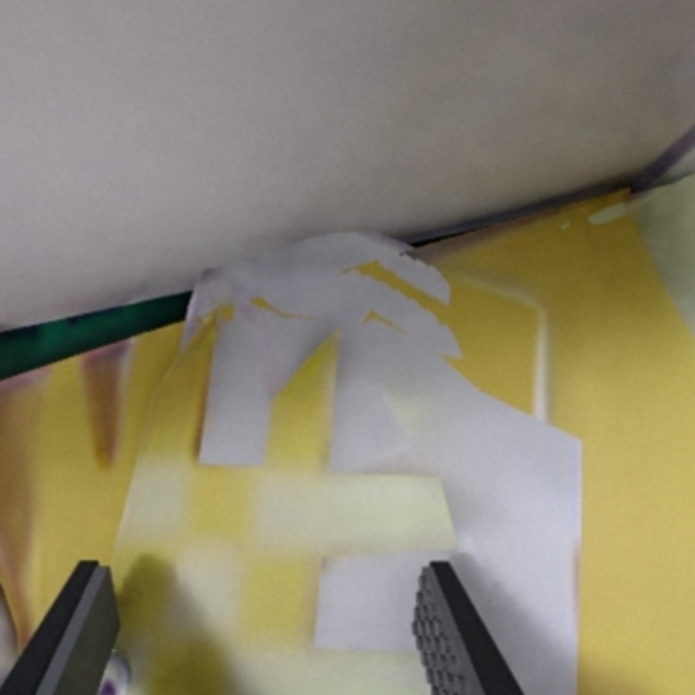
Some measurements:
est. distance the pale woven paper @ <247, 682> to the yellow paper sheet @ <608, 363>: 14 cm
the white paper @ <376, 395> camera distance: 15 cm
the pale woven paper @ <247, 682> depth: 11 cm
the point at <329, 534> distance from the white paper @ <376, 395>: 4 cm
the yellow paper sheet @ <608, 363> camera range: 17 cm
the point at <669, 686> depth estimate: 13 cm
